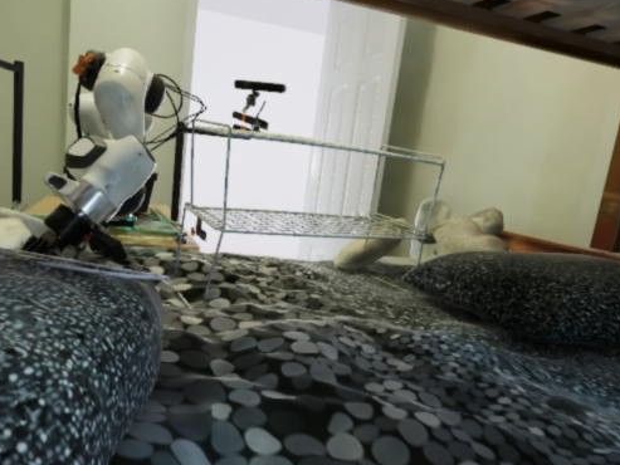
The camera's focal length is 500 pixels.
* **distance the wire shelf at <268, 137> to the dark speckled pillow at <597, 284>:** 69.4 cm.
* **distance from the surface at <481, 214> to the white clothes hanger at <92, 264>:** 124.5 cm.
* **the dark speckled pillow at <597, 284> depth (from camera):** 98.6 cm.
* **distance from camera to the wire shelf at <268, 137>:** 96.5 cm.
* **the white clothes hanger at <92, 264> depth from viewpoint:** 65.8 cm.
